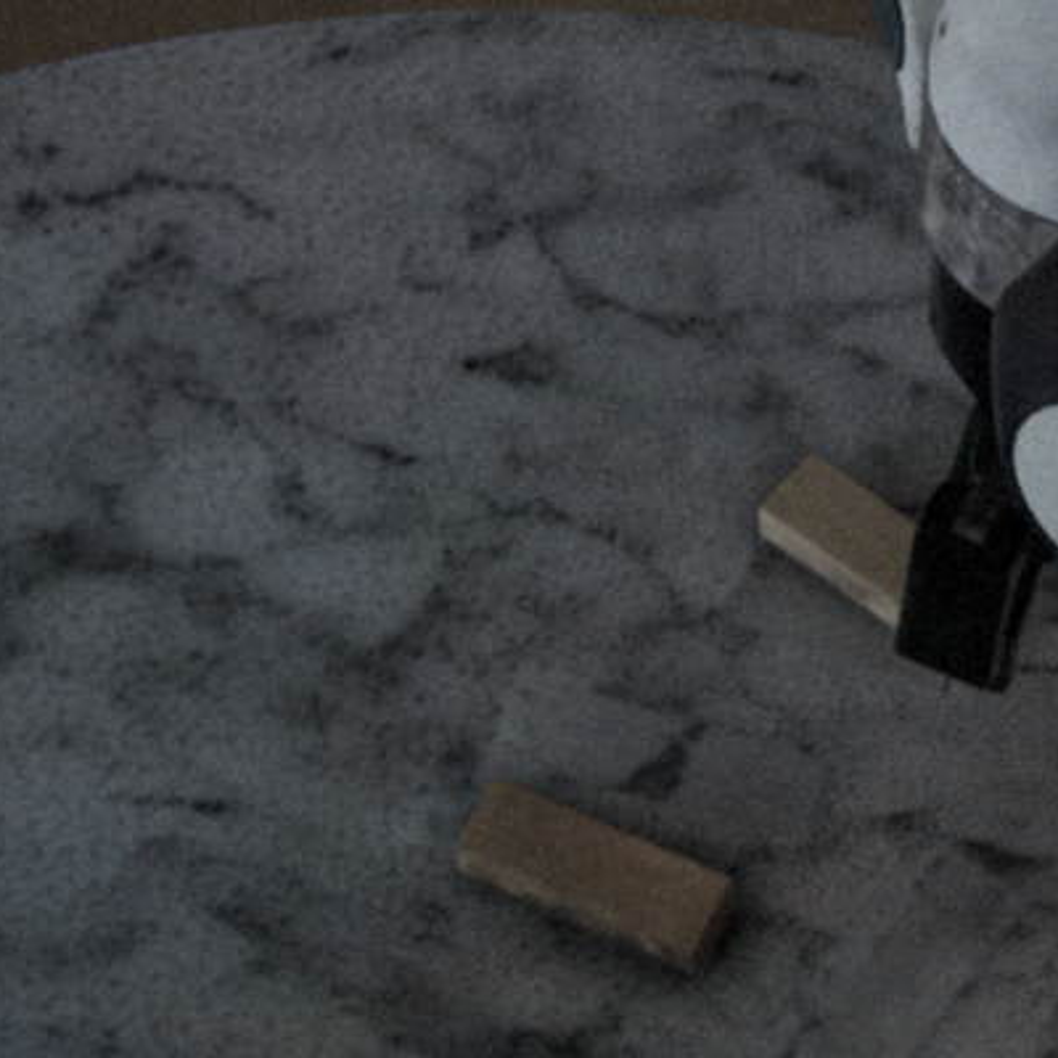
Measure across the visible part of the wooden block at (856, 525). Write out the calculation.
True size ≈ 2.8 cm
Edge pixels: (821, 576), (876, 497)
Apparent size = √((876 - 821)² + (576 - 497)²) = 96 px
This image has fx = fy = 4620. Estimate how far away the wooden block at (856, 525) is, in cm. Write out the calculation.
Depth = focal length · true size / apparent size = 4620 · 2.8 / 96 = 134.8 cm
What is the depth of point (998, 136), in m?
1.06
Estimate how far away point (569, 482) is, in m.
1.36
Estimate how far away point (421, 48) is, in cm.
144.4
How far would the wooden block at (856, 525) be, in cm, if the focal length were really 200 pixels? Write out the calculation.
Depth = focal length · true size / apparent size = 200 · 2.8 / 96 = 5.8 cm
